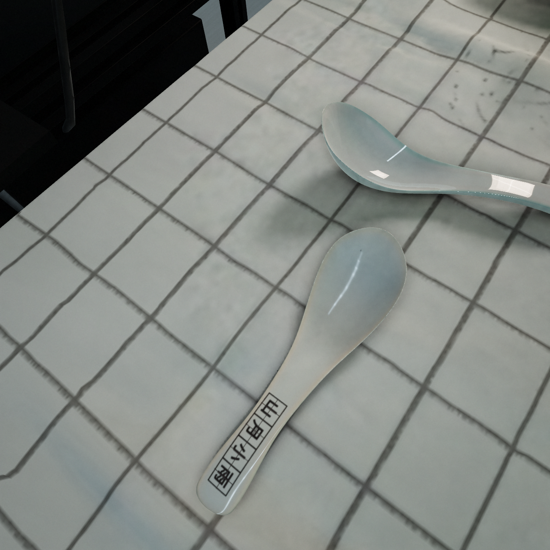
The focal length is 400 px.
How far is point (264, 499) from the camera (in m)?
0.154
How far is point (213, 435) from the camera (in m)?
0.166
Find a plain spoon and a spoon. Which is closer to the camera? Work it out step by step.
Plain spoon: pixel (371, 151), depth ≈ 21.4 cm
Spoon: pixel (369, 266), depth ≈ 17.6 cm
Compare the depths: 17.6 < 21.4
Answer: spoon
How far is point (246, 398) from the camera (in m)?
0.172
